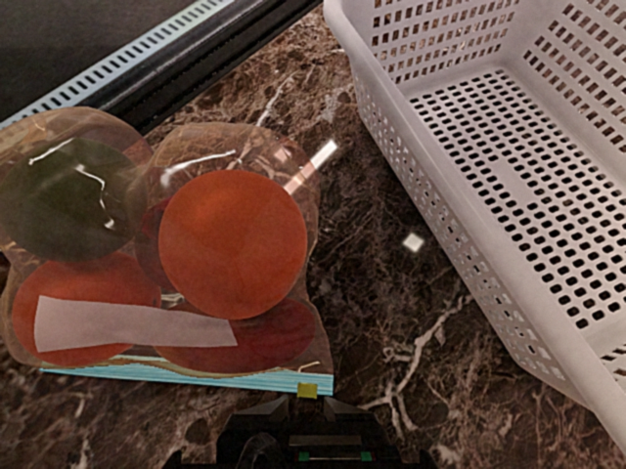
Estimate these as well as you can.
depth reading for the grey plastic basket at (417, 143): 14 cm
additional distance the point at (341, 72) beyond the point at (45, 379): 12 cm
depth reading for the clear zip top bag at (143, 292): 13 cm
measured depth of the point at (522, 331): 16 cm
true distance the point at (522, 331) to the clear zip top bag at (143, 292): 21 cm
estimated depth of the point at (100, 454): 18 cm
